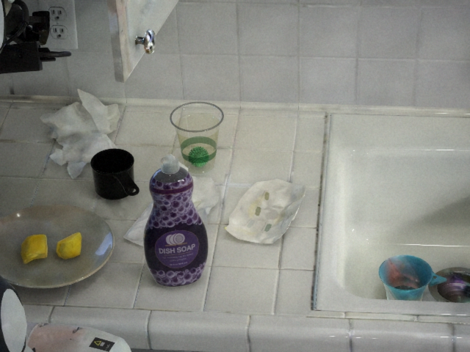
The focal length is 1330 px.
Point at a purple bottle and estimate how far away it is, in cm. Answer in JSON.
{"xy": [184, 244], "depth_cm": 207.8}
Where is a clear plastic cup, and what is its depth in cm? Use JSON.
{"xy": [192, 122], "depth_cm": 237.6}
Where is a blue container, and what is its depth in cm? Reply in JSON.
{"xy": [403, 281], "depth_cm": 240.3}
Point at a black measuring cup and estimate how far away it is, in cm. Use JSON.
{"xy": [104, 164], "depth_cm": 234.7}
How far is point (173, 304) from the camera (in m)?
2.093
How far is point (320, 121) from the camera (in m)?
2.497
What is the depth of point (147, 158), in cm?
241.8
